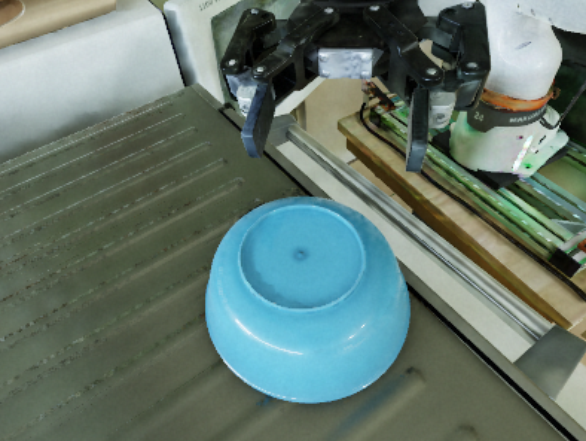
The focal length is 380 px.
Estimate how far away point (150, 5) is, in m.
0.458
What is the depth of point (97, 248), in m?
0.265
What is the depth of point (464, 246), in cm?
75.4
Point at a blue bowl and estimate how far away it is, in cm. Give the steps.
Position in the image: (330, 294)
Edges: (307, 196), (307, 401)
Size in the image = 401 - 196 = 205 px
Actual size: about 10.4 cm
Distance from the camera = focal length * actual size / size in the image = 380 * 10.4 / 205 = 19.3 cm
